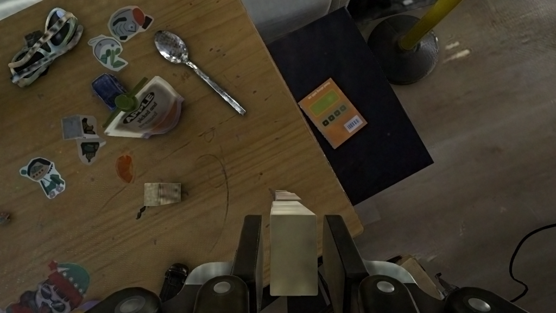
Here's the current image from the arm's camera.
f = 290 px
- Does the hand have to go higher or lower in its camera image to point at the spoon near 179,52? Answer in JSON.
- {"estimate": "up"}
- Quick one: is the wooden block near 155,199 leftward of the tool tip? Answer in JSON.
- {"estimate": true}
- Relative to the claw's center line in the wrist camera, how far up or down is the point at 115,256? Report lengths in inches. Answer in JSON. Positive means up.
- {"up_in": -6.6}
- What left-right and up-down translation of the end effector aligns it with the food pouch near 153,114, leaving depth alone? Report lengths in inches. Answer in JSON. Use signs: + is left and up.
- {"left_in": 5.9, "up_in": 0.9}
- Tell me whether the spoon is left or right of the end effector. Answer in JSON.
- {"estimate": "left"}
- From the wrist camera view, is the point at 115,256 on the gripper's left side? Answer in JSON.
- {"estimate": true}
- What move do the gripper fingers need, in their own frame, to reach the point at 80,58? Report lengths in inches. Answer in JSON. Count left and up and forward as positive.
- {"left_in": 11.3, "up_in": 3.5, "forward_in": 12.8}
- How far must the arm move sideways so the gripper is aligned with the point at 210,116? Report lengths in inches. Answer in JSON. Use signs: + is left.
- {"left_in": 4.0}
